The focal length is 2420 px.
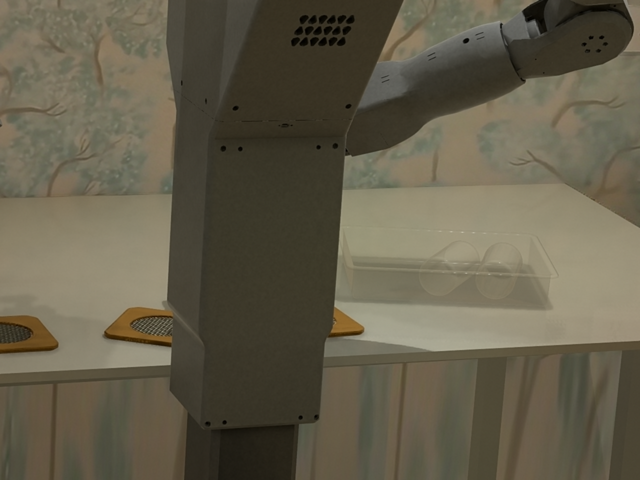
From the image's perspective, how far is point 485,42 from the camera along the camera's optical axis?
3376 mm

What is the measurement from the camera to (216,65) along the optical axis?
298.6 centimetres

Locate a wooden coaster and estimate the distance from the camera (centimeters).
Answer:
[27,340], 343.4 centimeters

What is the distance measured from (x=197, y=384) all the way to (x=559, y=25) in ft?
2.358

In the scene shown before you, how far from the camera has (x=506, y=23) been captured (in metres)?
3.397

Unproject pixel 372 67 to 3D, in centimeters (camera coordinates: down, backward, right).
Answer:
(-21.3, -297.6, 6.4)

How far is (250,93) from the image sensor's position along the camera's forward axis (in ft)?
9.716

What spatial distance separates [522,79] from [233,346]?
63.0cm

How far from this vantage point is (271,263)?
121.85 inches

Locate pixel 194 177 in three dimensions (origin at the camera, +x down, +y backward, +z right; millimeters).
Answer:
(-80, -3086, -160)

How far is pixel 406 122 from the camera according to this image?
3435mm

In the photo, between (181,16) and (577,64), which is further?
(577,64)

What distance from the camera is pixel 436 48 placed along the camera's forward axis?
341.3 centimetres

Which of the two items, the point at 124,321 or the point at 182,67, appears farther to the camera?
the point at 124,321

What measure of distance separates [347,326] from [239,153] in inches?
24.44

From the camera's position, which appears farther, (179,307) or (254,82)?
(179,307)

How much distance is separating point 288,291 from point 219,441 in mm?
222

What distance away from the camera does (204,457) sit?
3.194m
